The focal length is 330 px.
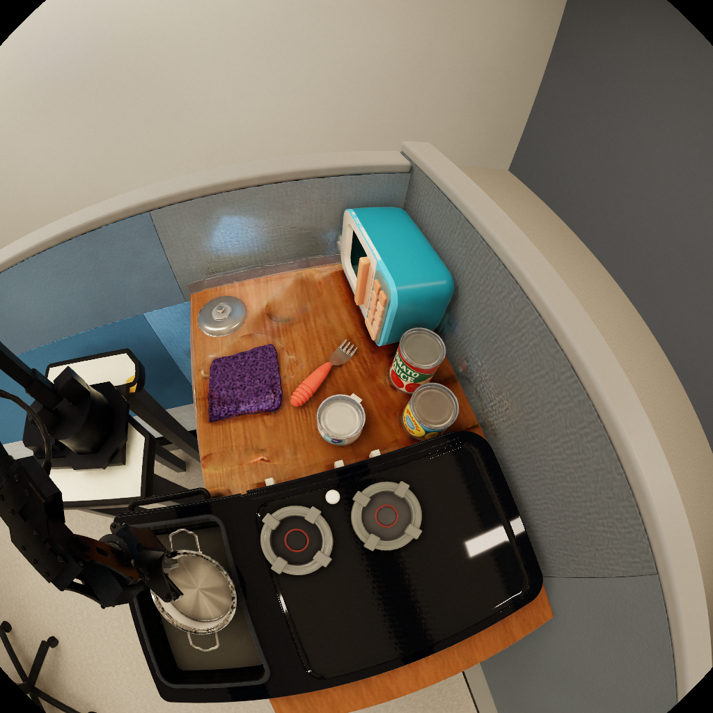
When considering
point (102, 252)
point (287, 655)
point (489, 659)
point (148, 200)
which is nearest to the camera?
point (287, 655)

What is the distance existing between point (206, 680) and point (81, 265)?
651mm

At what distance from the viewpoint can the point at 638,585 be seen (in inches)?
7.42

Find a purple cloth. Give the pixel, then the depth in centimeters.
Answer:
(249,390), 46.8 centimeters

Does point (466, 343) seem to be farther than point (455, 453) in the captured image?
Yes

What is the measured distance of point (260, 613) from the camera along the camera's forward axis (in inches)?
10.94

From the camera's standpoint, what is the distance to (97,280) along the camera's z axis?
449mm

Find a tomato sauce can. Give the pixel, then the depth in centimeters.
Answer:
(413, 348), 44.6 centimeters

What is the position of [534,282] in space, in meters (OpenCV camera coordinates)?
(0.196, -0.082, 0.316)

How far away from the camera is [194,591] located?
0.913ft

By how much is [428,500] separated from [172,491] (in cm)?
45.3

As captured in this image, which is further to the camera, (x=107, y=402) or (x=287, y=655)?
(x=107, y=402)

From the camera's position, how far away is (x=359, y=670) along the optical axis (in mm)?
250

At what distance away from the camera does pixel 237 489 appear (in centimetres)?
39.6

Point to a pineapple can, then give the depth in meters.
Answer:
[427, 409], 0.431 meters

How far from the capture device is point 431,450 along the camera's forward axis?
1.325ft

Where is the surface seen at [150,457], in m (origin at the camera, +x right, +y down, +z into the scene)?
(-0.320, 0.157, 0.420)

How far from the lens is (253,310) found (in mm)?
555

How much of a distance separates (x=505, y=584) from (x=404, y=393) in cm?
31.8

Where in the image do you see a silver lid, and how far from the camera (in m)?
(220,312), 0.533 m

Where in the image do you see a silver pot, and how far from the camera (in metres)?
[208,605], 0.274 metres

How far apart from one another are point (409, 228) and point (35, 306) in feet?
2.401
